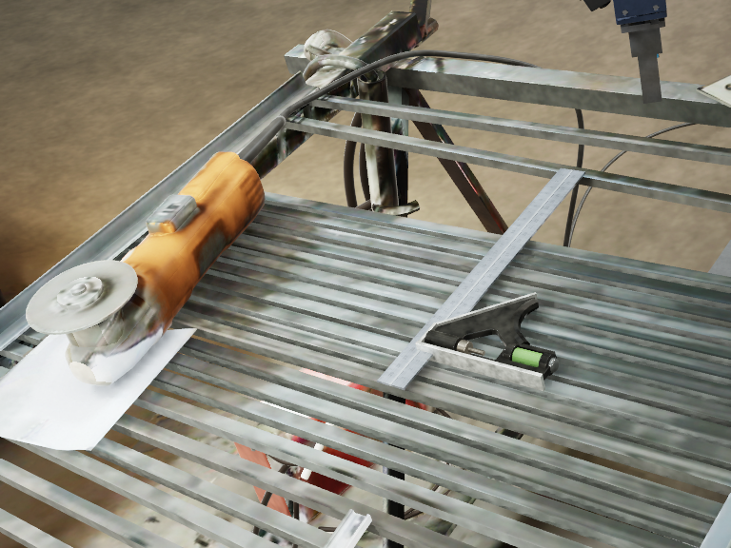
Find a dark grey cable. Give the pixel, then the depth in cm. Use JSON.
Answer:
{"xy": [350, 77], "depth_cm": 131.3}

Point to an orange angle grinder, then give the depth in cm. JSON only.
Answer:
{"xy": [111, 317], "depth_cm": 93.5}

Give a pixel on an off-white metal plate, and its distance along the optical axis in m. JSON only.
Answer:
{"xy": [718, 86], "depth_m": 1.195}

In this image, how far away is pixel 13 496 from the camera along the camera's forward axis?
2243 mm

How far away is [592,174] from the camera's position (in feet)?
3.422

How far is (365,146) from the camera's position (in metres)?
1.413

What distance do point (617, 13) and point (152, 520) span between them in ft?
4.682

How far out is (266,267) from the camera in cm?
105.1

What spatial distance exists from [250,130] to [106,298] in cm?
39.3

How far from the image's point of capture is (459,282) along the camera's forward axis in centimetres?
96.5

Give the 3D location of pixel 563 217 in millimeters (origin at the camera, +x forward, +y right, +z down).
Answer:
(2532, 435, -124)

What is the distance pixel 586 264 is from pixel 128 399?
1.277 feet

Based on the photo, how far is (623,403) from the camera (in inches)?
31.74

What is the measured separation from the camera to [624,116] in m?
2.806

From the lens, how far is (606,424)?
0.794 meters

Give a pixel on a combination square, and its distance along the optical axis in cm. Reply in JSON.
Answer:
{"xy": [444, 343], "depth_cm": 88.5}

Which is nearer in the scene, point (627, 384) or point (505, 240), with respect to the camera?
point (627, 384)

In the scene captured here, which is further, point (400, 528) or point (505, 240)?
point (505, 240)

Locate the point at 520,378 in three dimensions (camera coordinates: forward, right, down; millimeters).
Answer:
(841, 113, 76)

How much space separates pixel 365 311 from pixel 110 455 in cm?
23.7

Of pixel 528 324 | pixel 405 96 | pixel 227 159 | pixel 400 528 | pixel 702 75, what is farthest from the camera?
pixel 702 75
